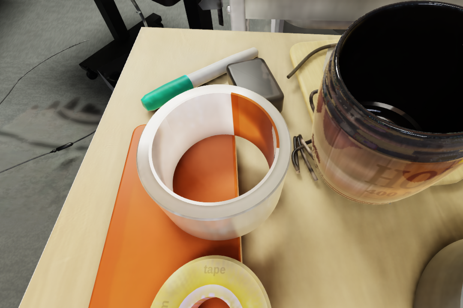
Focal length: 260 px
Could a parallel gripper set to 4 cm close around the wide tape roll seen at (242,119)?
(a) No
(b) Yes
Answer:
a
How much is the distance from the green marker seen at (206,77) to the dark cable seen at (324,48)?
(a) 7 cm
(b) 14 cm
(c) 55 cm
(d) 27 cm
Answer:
b
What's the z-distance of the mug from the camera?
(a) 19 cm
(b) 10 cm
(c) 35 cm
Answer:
a
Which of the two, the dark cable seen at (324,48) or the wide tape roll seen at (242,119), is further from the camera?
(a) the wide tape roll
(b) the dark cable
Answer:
b
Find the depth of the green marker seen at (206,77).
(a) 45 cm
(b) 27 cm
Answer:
b
